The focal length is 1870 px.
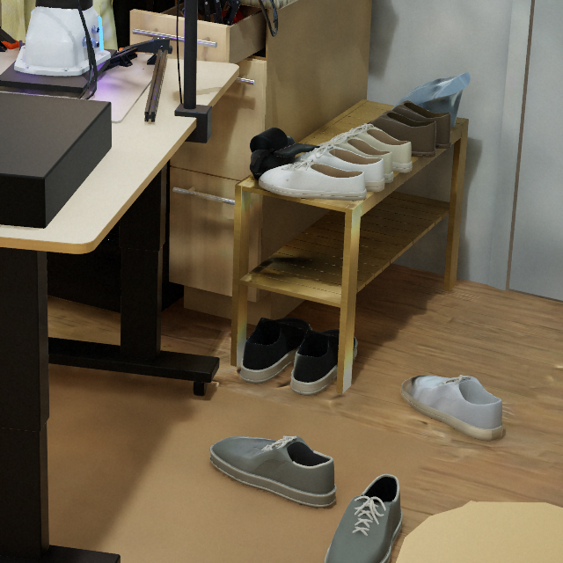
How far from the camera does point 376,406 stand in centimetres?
411.8

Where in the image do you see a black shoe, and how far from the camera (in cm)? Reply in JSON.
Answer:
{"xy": [317, 350], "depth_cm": 423.5}

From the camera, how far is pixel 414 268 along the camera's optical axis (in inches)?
189.90

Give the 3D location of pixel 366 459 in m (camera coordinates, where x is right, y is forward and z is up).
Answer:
(0.177, 3.900, -0.372)

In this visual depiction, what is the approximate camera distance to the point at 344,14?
4.470m

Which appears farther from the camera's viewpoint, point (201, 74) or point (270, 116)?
point (270, 116)

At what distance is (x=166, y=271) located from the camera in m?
4.446

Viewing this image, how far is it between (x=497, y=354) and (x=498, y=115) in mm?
609

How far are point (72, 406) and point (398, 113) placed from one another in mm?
1023

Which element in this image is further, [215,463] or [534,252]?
[534,252]

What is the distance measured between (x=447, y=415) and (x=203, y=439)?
532 millimetres

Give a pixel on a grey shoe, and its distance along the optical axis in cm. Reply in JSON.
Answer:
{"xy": [363, 537], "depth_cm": 350.9}

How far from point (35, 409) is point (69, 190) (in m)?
0.387

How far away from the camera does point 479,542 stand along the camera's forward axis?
240.3 cm

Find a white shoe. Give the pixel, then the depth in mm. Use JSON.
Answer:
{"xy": [317, 179], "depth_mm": 4018}

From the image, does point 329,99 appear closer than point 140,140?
No

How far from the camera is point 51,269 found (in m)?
4.476

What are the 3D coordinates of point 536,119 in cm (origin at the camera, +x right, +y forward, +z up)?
(61.5, 451.2, 39.2)

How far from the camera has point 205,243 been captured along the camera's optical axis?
4.365 meters

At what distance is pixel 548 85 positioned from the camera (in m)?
4.467
